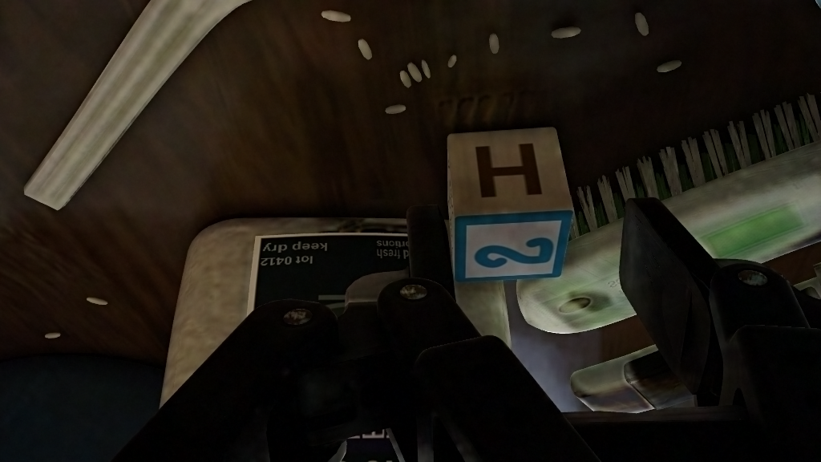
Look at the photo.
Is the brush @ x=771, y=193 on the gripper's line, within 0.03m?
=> No
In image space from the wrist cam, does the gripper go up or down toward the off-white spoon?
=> Up
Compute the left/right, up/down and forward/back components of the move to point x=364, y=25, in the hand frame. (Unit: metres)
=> Left: 0.036m, then up: 0.042m, then forward: 0.033m
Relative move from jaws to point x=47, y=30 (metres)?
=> Left: 0.111m, then up: 0.041m, then forward: 0.033m
